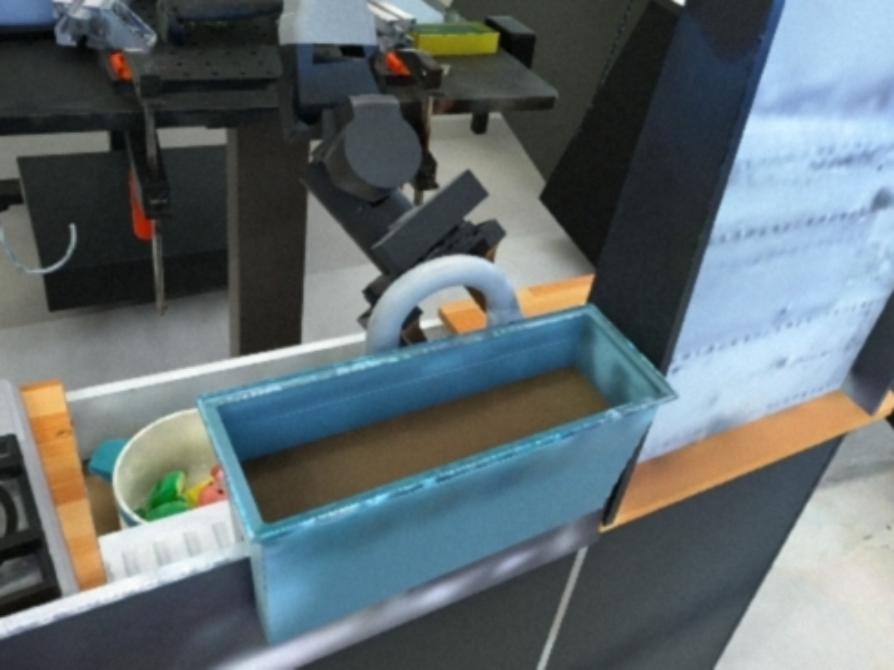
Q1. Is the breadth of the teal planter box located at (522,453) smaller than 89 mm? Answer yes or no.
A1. No.

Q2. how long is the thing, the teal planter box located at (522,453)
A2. 259 mm.

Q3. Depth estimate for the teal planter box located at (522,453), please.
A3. 441 mm.

